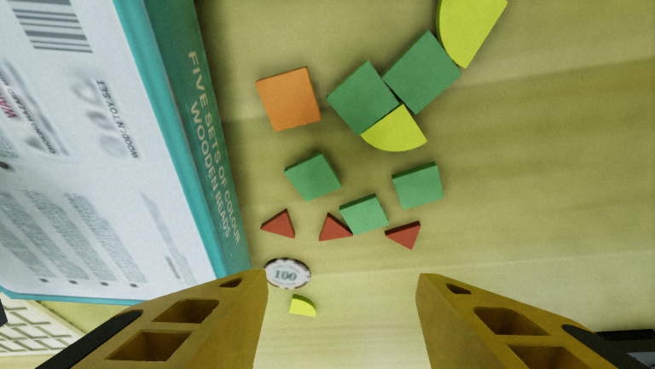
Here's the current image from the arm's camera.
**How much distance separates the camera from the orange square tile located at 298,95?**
0.120 meters

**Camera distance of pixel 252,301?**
0.075 meters

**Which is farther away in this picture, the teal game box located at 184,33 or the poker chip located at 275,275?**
the poker chip

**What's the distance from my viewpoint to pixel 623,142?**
0.135 meters

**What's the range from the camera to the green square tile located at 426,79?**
0.114 meters

